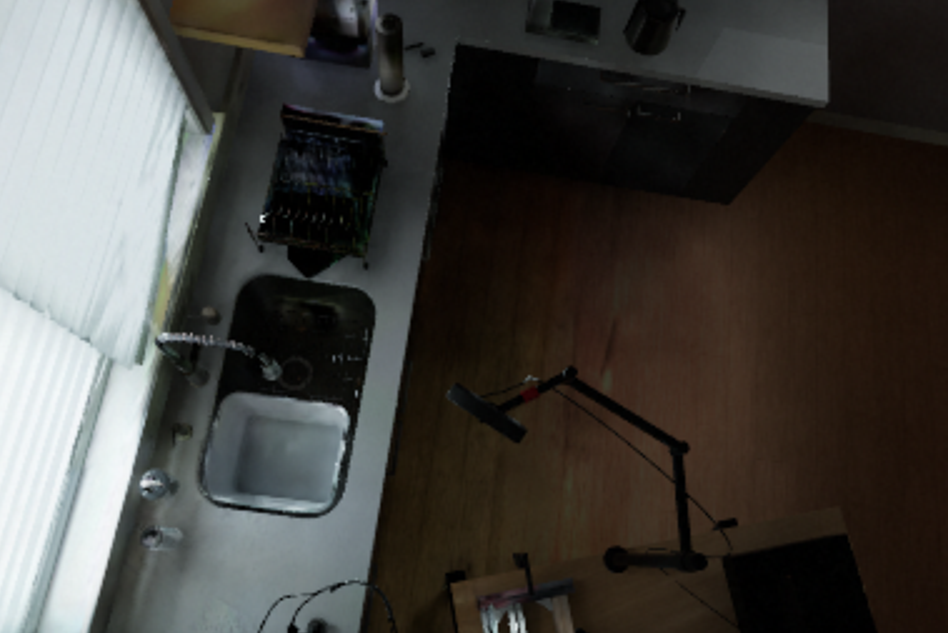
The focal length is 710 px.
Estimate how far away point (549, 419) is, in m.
3.00
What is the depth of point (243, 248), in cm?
210.5
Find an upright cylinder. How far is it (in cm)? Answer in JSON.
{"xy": [391, 78], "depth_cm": 219.6}
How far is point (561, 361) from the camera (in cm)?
307.2
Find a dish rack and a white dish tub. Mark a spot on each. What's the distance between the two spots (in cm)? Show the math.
Dish rack: pixel (343, 196), depth ≈ 205.9 cm
White dish tub: pixel (291, 431), depth ≈ 219.5 cm
Offset in the image plane ≈ 72.0 cm
Depth offset = 219.5 - 205.9 = 13.6 cm
Straight-line distance = √(offset in the image plane² + depth offset²) = √(72.0² + 13.6²) = 73.3 cm
